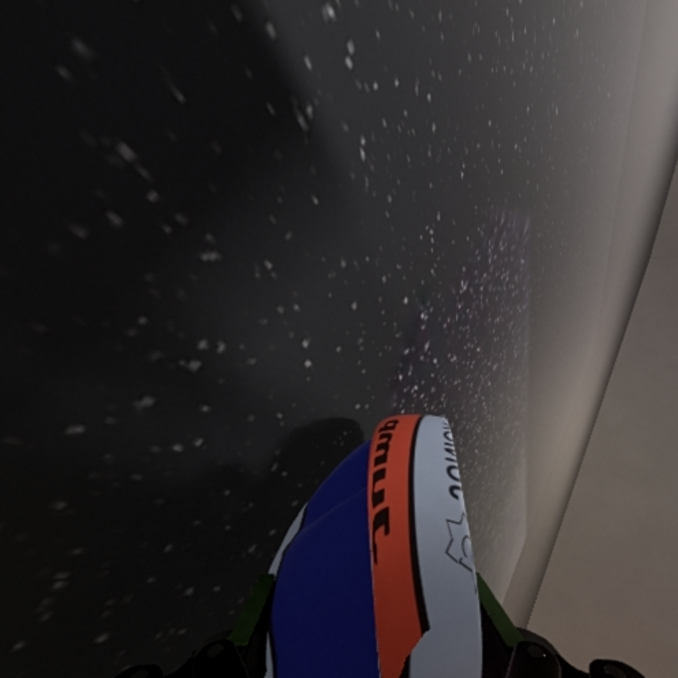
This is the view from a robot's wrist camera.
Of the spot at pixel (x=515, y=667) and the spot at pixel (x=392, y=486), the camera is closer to the spot at pixel (x=515, y=667).
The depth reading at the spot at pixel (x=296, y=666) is 0.075 m.
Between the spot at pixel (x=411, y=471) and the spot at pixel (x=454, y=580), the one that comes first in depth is the spot at pixel (x=454, y=580).
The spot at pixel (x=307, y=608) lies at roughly 0.085 m from the camera.
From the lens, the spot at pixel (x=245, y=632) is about 0.080 m away.
